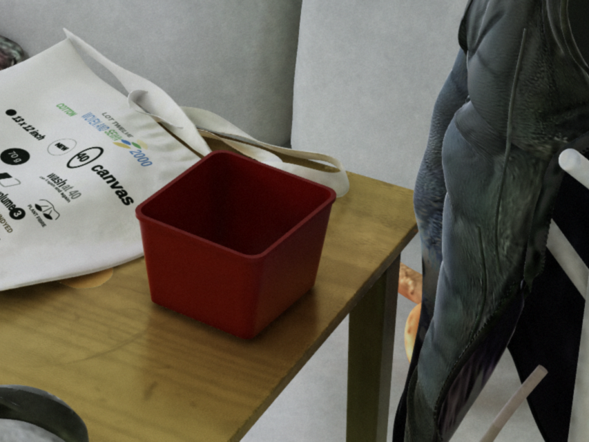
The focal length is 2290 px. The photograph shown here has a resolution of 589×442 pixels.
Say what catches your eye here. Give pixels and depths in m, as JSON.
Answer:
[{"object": "white bag", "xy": [46, 185], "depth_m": 2.123}, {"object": "red tub", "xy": [245, 271], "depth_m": 1.901}]

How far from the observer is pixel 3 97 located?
226.8 cm

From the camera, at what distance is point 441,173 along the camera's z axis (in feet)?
6.544

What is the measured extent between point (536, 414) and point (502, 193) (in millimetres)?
562

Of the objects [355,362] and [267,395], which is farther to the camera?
[355,362]

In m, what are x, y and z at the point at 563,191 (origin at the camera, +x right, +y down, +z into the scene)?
(0.253, -0.028, 2.152)

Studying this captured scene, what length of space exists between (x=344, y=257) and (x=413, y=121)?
995 mm

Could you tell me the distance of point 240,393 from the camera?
189.0 cm

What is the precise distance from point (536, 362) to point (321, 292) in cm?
36.0

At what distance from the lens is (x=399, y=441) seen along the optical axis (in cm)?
216.5

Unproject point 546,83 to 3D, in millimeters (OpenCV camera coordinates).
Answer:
(194, -106, 1763)

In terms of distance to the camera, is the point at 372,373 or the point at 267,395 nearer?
the point at 267,395

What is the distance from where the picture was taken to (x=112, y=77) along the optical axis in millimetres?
3329

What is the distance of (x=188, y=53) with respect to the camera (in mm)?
3235

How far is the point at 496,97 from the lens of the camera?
1.792 meters

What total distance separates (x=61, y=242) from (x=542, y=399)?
541mm

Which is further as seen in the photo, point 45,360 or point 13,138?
point 13,138

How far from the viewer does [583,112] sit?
1738mm
